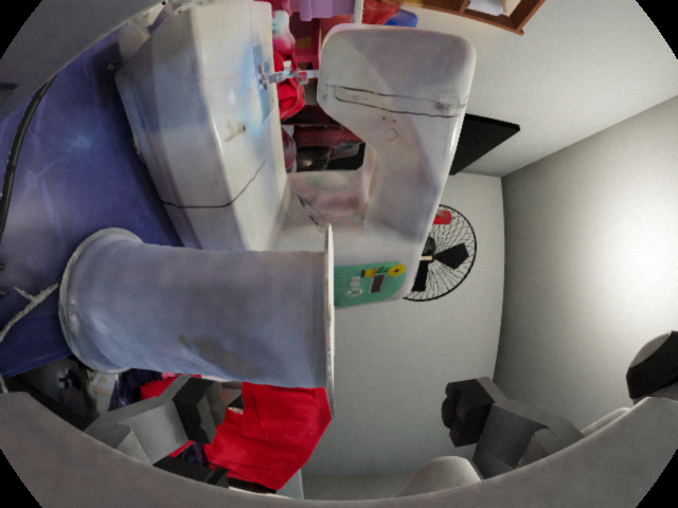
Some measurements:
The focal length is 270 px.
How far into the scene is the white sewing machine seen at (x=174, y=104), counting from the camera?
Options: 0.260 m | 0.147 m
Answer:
0.147 m
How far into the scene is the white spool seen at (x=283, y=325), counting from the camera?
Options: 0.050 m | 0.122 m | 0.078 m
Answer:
0.122 m
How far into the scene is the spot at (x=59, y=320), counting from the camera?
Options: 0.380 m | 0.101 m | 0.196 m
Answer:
0.101 m
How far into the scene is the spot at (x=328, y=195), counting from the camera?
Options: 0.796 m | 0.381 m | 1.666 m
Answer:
0.381 m
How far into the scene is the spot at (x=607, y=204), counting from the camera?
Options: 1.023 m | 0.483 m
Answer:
1.023 m
